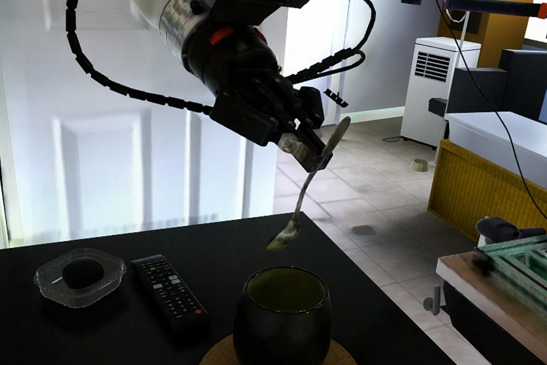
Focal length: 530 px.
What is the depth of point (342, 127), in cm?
46.3
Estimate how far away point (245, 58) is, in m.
0.51
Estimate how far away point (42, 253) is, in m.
0.77
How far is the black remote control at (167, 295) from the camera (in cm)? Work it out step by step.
Actual size ≈ 4.4 cm
Edges: (156, 303), (184, 284)
Size in the image = √((184 − 156)² + (303 − 284)²) = 34 px
Distance = focal length × actual size / size in the image = 530 × 4.4 / 34 = 68.6 cm
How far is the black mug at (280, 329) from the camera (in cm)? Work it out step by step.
Actual size ≈ 10.2 cm
Edges: (233, 329), (332, 329)
Size in the image = 332 − 233 = 99 px
Distance = focal length × actual size / size in the image = 530 × 10.2 / 99 = 54.6 cm
